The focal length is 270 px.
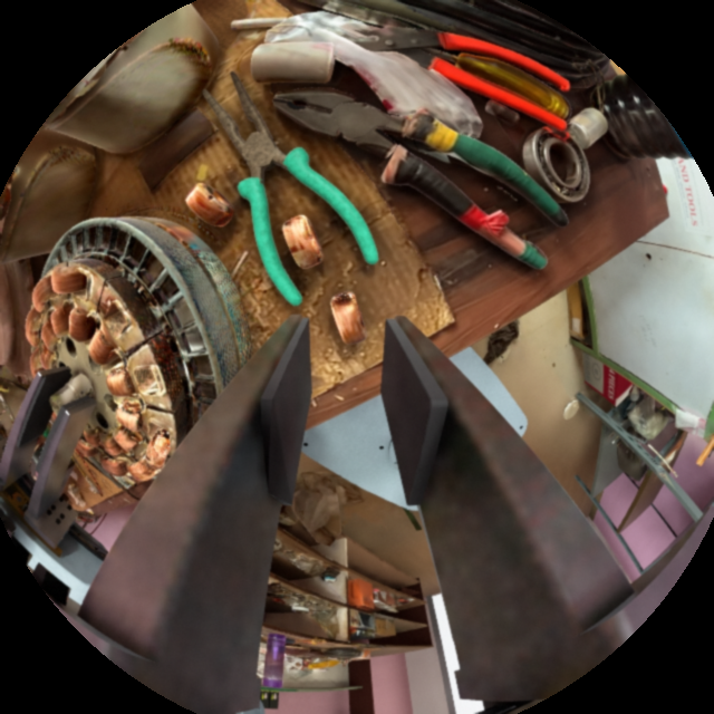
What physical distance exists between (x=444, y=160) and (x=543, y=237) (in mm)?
88

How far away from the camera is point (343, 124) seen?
10.6 centimetres

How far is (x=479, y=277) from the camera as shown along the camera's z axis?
0.16 metres

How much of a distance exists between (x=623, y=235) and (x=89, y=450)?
458mm

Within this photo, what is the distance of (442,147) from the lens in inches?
4.42

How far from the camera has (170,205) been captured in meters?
0.12

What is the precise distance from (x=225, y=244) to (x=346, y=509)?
1.47 metres

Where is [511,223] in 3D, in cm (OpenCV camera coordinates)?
(10.1, -8.7, 14.1)

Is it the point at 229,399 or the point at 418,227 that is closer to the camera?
the point at 229,399

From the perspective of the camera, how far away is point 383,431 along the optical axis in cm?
66.7

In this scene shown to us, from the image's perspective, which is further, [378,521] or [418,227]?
[378,521]

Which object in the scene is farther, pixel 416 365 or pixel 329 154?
pixel 329 154

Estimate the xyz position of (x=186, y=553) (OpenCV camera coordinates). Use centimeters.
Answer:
(-1.5, 1.7, 1.5)

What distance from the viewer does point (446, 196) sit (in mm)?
121

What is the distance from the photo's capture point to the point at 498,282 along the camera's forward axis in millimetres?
157

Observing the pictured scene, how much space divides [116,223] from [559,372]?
57.28 inches

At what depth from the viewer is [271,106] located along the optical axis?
0.10 m
